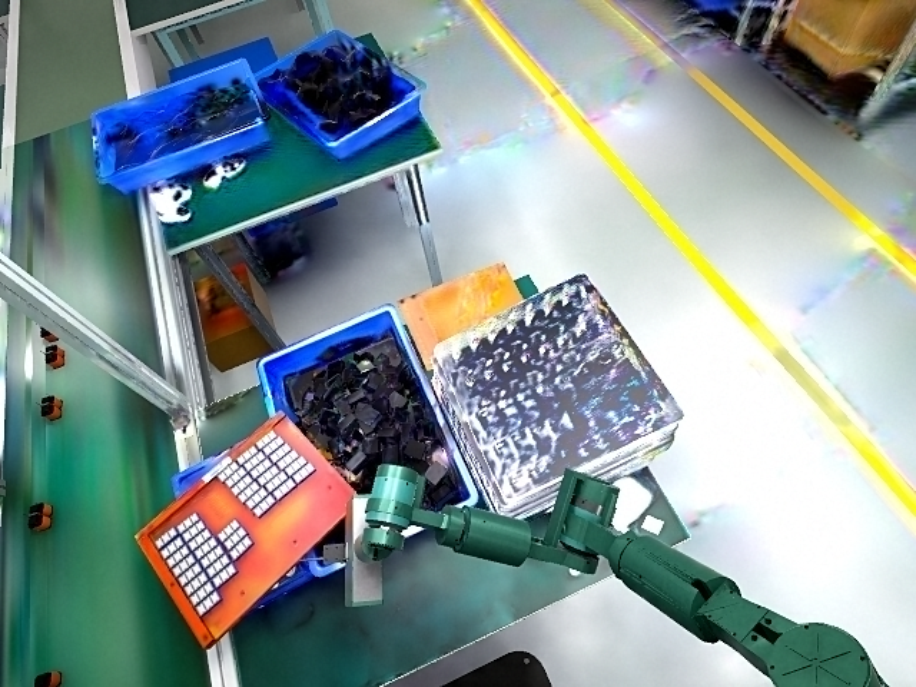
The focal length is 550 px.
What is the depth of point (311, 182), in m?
1.70
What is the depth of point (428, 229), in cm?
204.8
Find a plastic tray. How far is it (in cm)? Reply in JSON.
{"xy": [578, 435], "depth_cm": 96.7}
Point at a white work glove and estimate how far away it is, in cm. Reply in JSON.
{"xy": [161, 193], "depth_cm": 171.8}
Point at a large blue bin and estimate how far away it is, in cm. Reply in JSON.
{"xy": [329, 344], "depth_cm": 131.9}
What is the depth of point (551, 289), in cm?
112.8
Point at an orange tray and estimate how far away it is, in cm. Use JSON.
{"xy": [285, 528], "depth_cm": 101.4}
